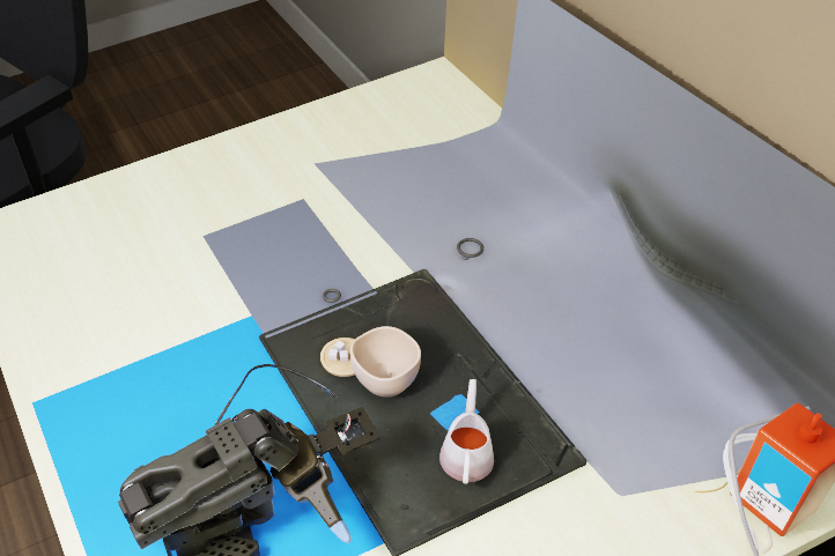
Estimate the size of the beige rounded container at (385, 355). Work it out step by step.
Real span ≈ 8.4 cm
Opposite edges: (356, 376), (418, 345)
Apparent span = sqrt((418 - 356)^2 + (376 - 345)^2) = 69 px
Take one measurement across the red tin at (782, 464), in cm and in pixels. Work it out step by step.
Real span ≈ 9.8 cm
Opposite edges: (751, 446), (828, 492)
Apparent span = sqrt((828 - 751)^2 + (492 - 446)^2) = 90 px
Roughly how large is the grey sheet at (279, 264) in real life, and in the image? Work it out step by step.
Real span ≈ 16.6 cm
Opposite edges: (232, 284), (337, 242)
Apparent span = sqrt((337 - 232)^2 + (284 - 242)^2) = 113 px
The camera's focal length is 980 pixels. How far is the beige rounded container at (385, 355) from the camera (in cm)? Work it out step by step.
Depth = focal length * real span / apparent span = 980 * 8.4 / 69 = 119.3 cm
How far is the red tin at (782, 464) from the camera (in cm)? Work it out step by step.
Depth = focal length * real span / apparent span = 980 * 9.8 / 90 = 106.7 cm
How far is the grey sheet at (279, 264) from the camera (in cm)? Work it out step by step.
Depth = focal length * real span / apparent span = 980 * 16.6 / 113 = 144.0 cm
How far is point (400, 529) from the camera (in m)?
1.077
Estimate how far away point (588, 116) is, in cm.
134.9
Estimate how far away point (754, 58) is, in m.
1.078
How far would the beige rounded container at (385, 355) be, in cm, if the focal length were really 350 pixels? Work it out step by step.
Depth = focal length * real span / apparent span = 350 * 8.4 / 69 = 42.6 cm
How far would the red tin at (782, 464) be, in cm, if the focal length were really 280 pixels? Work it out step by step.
Depth = focal length * real span / apparent span = 280 * 9.8 / 90 = 30.5 cm
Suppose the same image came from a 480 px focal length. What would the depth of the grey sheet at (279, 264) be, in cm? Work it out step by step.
Depth = focal length * real span / apparent span = 480 * 16.6 / 113 = 70.5 cm
